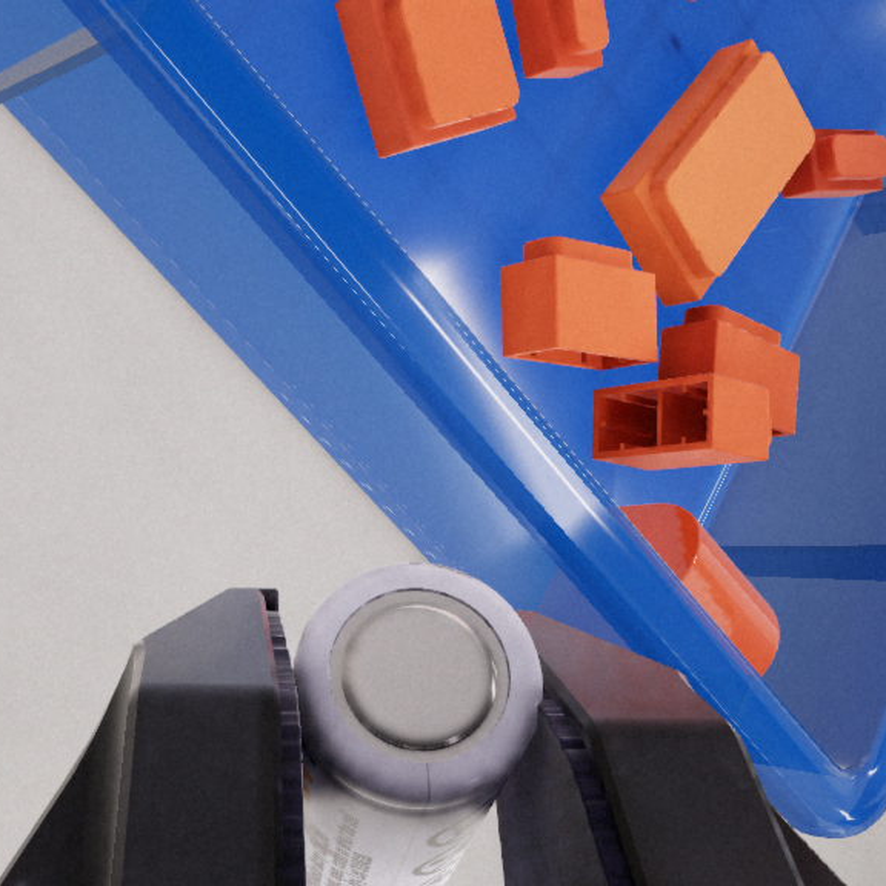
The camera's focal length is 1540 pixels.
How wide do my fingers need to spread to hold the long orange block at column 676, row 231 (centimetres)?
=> It measures about 3.2 cm.
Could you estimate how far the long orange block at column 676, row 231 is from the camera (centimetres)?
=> The long orange block at column 676, row 231 sits about 33.9 cm away.
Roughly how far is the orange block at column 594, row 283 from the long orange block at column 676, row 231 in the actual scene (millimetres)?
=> The distance is about 36 mm.
